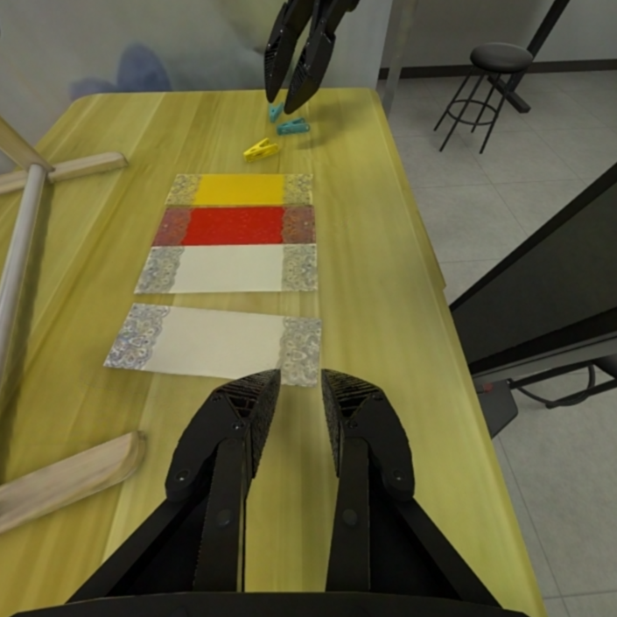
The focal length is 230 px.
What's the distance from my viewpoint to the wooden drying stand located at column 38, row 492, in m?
0.166 meters.
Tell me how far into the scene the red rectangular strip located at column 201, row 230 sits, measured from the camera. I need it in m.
0.297 meters.
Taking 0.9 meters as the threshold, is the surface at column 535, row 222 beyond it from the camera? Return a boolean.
true
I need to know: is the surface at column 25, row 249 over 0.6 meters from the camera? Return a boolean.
false
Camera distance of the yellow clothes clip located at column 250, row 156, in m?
It's 0.361 meters away.
